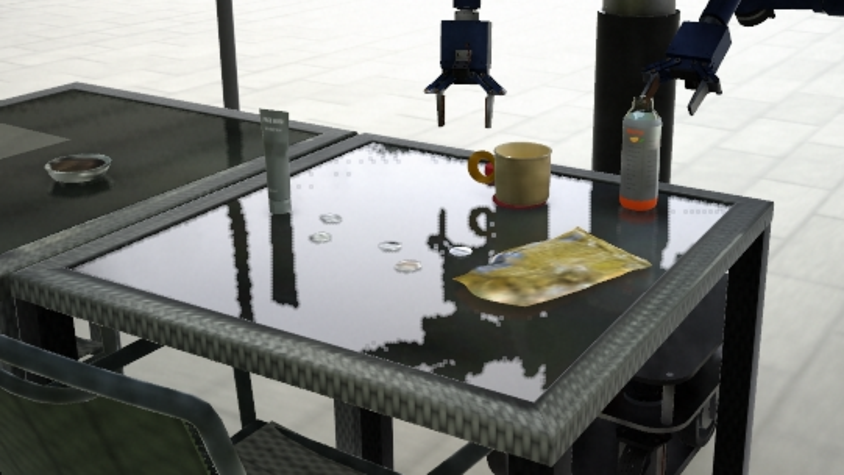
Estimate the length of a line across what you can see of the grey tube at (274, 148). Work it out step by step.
Real size ≈ 14.0 cm
Edge pixels: (273, 109), (276, 201)
Size in pixels = sqrt((276 - 273)^2 + (201 - 109)^2) = 92 px
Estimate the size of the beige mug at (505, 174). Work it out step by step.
Real size ≈ 13.6 cm
Edge pixels: (469, 174), (550, 174)
Size in pixels = 550 - 469 = 81 px
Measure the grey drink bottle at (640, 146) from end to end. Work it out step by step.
Real size ≈ 17.8 cm
Edge pixels: (638, 210), (643, 95)
Size in pixels = sqrt((643 - 638)^2 + (210 - 95)^2) = 115 px
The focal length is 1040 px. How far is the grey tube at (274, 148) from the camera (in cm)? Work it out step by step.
Depth = focal length * real size / size in pixels = 1040 * 14.0 / 92 = 158.3 cm
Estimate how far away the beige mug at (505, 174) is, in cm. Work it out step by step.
Depth = focal length * real size / size in pixels = 1040 * 13.6 / 81 = 174.6 cm
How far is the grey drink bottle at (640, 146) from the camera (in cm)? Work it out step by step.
Depth = focal length * real size / size in pixels = 1040 * 17.8 / 115 = 161.0 cm
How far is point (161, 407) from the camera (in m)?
0.832
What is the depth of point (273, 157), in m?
1.578
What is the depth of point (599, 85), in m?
2.016
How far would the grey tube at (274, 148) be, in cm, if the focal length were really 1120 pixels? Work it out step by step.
Depth = focal length * real size / size in pixels = 1120 * 14.0 / 92 = 170.4 cm
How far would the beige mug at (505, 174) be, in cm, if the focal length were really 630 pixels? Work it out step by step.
Depth = focal length * real size / size in pixels = 630 * 13.6 / 81 = 105.8 cm
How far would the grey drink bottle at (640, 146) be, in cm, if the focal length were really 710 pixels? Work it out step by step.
Depth = focal length * real size / size in pixels = 710 * 17.8 / 115 = 109.9 cm
